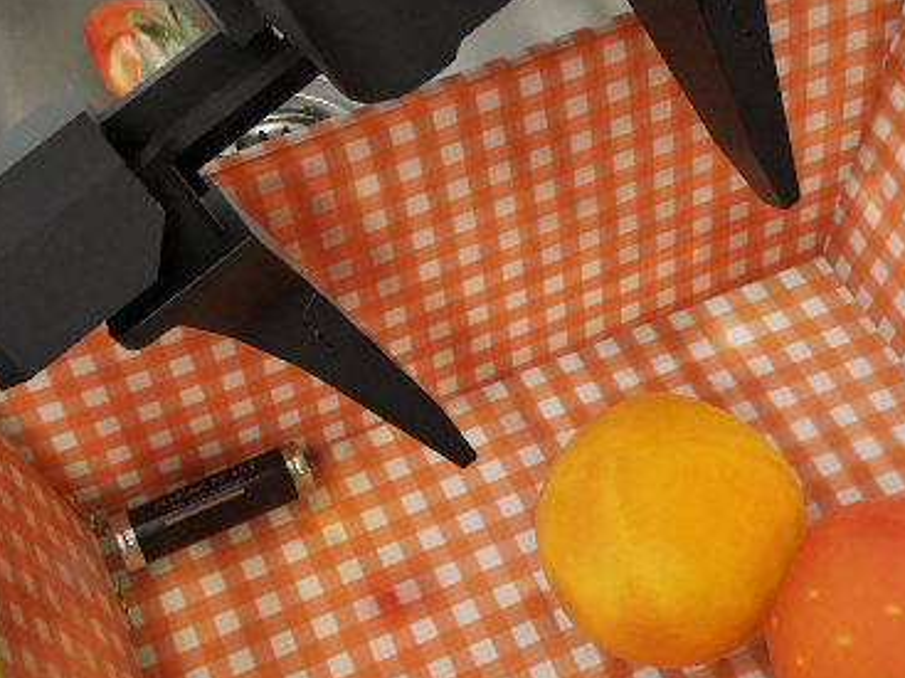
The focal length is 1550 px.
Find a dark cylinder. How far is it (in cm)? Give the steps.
Position in the image: (144, 526)
Edge pixels: (118, 545), (307, 464)
Apparent span = √((307 − 118)² + (545 − 464)²) = 206 px
Actual span ≈ 4.9 cm
Distance from the camera = focal length × actual span ÷ apparent span = 1550 × 4.9 ÷ 206 = 36.9 cm
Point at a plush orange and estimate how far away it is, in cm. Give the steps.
Position in the image: (721, 533)
Edge pixels: (609, 652), (720, 409)
Apparent span = √((720 − 609)² + (652 − 409)²) = 267 px
Actual span ≈ 5.7 cm
Distance from the camera = focal length × actual span ÷ apparent span = 1550 × 5.7 ÷ 267 = 33.1 cm
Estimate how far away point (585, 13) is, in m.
0.692
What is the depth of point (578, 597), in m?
0.330
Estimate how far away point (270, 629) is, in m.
0.364
